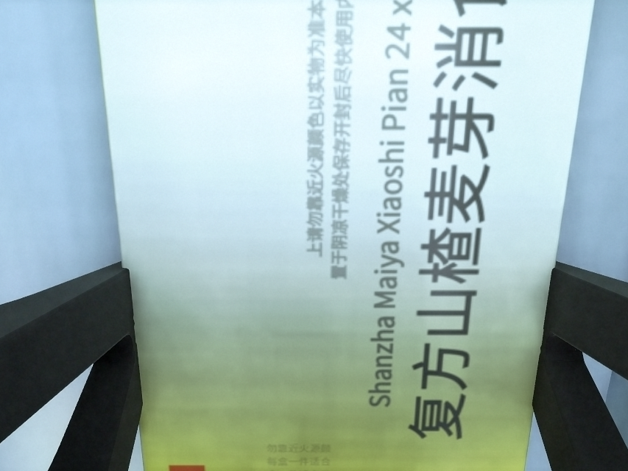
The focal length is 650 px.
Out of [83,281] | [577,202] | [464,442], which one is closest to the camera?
[83,281]

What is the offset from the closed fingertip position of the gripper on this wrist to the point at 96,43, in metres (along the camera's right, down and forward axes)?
(-0.044, -0.045, 0.006)

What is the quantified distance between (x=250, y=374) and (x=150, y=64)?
5.0cm

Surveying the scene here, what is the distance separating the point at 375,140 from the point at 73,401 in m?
0.097

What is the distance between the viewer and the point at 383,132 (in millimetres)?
90

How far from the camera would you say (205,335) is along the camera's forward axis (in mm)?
101

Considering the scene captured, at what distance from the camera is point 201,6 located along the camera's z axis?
8.4 cm

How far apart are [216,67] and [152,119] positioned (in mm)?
11

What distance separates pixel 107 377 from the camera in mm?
97

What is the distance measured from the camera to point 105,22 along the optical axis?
84 millimetres

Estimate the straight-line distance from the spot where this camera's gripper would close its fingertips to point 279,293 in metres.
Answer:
0.017

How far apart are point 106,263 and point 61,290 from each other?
0.054m

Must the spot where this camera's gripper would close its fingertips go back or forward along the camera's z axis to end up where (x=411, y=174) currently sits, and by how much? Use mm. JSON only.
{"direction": "back", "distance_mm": 21}

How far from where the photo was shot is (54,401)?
0.144m

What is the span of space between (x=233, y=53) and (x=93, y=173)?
2.12 inches

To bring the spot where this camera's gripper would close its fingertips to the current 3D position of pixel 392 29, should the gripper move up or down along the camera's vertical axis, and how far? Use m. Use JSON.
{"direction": "up", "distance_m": 0.036}

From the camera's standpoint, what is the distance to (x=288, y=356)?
10.2cm

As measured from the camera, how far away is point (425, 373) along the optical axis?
0.340 ft

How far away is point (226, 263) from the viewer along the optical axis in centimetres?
9.6

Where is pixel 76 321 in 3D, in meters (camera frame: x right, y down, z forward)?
(-0.028, 0.010, 0.076)

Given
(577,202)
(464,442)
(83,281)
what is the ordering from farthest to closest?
(577,202), (464,442), (83,281)

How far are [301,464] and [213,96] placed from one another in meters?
0.063

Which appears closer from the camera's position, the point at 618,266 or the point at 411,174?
the point at 411,174

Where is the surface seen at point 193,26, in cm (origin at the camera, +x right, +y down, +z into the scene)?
(-1.6, -2.7, 8.5)

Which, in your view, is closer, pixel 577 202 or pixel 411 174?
pixel 411 174

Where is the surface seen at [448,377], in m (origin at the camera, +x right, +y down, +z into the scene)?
(0.022, 0.023, 0.104)

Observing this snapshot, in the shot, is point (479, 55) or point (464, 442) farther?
point (464, 442)
